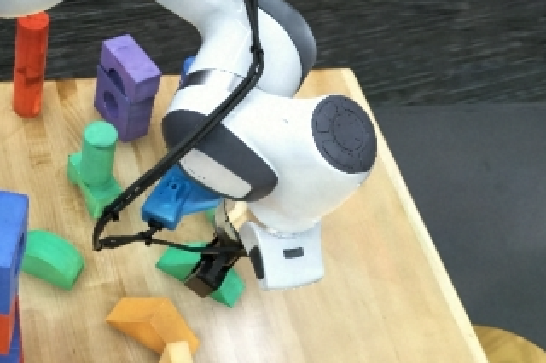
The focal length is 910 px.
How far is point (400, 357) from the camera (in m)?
1.072
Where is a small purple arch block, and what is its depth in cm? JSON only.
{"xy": [123, 60], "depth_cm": 110.0}
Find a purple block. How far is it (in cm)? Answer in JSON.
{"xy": [118, 104], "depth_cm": 113.8}
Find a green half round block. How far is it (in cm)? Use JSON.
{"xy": [50, 261], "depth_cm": 99.6}
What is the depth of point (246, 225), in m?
0.854
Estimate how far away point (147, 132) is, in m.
1.184
